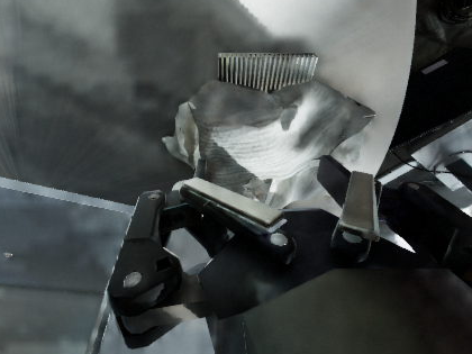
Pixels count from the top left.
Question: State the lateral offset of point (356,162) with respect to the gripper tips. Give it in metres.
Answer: 0.141 metres to the right

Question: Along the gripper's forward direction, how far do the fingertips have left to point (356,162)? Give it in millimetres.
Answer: 80 millimetres

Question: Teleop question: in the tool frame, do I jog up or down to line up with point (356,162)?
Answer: down

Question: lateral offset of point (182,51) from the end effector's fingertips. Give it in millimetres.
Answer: 62 millimetres to the left

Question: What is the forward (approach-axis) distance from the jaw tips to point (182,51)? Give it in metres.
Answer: 0.036 metres

